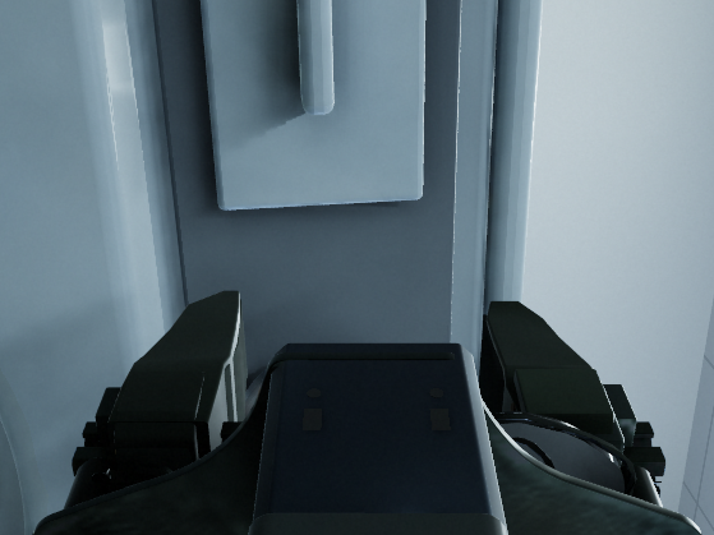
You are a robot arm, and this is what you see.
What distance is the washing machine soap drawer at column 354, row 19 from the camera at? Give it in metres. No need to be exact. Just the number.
0.21
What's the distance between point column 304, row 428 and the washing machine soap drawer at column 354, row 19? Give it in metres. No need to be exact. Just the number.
0.12
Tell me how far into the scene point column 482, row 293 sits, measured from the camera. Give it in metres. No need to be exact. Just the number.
0.26
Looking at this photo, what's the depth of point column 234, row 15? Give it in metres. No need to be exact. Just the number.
0.21
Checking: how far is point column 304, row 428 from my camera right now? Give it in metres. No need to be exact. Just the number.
0.12
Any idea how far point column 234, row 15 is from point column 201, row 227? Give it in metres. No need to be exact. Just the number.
0.05
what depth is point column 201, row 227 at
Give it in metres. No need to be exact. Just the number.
0.24
